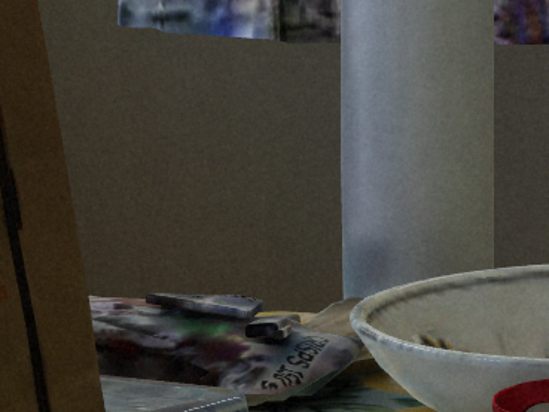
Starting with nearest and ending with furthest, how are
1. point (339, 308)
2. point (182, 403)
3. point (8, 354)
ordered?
point (8, 354) → point (182, 403) → point (339, 308)

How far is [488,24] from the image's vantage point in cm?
235.9

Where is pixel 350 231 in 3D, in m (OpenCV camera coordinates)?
(0.048, 0.016, 2.376)

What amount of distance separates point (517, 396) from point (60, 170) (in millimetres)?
275

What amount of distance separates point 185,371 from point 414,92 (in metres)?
0.244

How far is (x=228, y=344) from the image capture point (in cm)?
222.5

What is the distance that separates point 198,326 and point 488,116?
0.805 ft

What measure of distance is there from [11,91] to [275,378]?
0.492 m

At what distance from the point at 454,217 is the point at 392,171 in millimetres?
49

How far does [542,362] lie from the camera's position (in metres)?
1.943

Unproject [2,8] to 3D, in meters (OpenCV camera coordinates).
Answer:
(-0.124, -0.090, 1.728)

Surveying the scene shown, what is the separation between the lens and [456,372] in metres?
1.979

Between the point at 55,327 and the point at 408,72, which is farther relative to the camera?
the point at 408,72

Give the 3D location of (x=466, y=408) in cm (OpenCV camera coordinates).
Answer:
(10.1, 10.7, 200.2)

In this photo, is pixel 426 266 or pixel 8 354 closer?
pixel 8 354

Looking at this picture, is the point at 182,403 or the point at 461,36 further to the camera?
the point at 461,36

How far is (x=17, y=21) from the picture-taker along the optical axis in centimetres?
174.0

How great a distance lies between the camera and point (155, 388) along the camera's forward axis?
1.910 meters

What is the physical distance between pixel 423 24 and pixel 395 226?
127 millimetres

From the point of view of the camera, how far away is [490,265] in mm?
2383

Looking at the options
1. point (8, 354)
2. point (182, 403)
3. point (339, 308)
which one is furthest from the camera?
point (339, 308)

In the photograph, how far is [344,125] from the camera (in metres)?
2.373

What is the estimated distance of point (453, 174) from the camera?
2.349m
